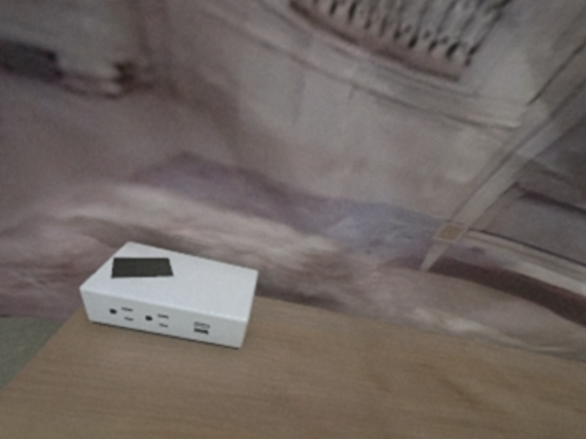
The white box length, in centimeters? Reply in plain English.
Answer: I'd say 13.8 cm.
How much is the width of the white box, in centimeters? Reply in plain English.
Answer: The white box: about 8.2 cm.
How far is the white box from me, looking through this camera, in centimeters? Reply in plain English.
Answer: Around 20.9 cm.
